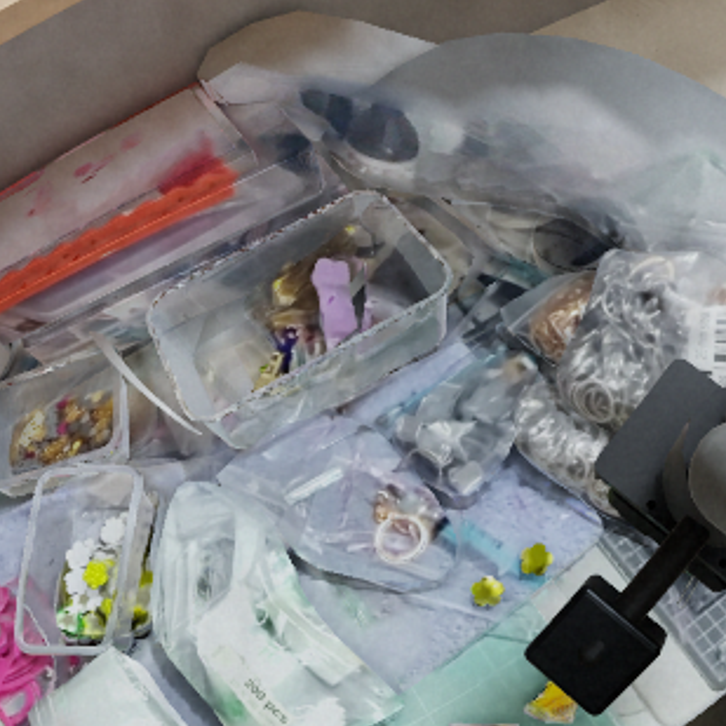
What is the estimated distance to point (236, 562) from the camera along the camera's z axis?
1.528 ft

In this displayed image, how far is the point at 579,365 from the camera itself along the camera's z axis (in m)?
0.456

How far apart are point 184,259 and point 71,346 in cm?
11.5

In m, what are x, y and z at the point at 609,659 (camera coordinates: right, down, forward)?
(0.095, 0.114, 0.261)

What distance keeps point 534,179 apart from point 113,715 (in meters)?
0.470

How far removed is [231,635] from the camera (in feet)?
1.420

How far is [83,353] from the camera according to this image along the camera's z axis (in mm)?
554

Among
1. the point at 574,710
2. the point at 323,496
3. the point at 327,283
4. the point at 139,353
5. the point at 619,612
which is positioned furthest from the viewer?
the point at 139,353

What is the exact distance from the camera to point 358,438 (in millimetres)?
506

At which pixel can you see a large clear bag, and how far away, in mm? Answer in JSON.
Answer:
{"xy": [696, 184], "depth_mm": 483}

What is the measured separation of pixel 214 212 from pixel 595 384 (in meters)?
0.294

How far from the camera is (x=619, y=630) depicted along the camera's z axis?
260mm

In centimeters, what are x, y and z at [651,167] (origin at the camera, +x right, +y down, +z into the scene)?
(20.9, -13.8, 49.8)

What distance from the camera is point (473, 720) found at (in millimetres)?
407

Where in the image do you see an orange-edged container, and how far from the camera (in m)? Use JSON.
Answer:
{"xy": [64, 210], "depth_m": 0.525}

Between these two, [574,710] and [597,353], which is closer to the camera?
[574,710]

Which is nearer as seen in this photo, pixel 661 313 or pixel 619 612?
pixel 619 612

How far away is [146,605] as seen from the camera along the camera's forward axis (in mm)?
469

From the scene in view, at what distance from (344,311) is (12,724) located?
373mm
